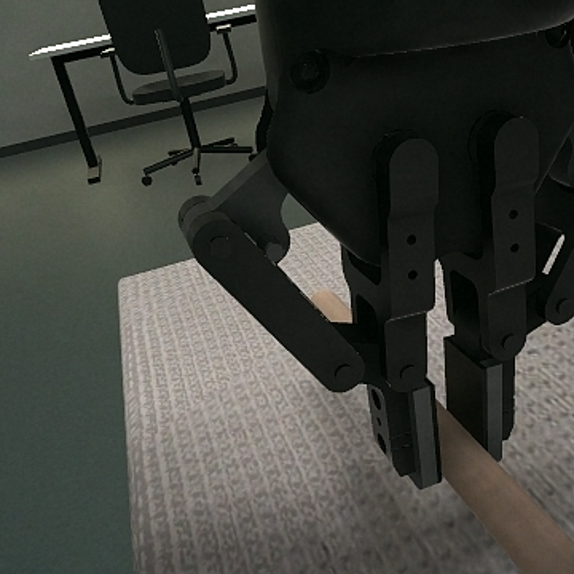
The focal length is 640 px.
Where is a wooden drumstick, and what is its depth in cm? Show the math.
Position in the image: (509, 517)
Opposite edges: (481, 523), (519, 486)
Size in pixels = sqrt((519 - 481)**2 + (523 - 486)**2) = 53 px
Physical size ~ 1.4 cm
Distance from the camera = focal length * physical size / size in pixels = 640 * 1.4 / 53 = 16.9 cm
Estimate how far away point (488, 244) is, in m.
0.161
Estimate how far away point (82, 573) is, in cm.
110.9
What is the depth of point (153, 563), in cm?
23.3
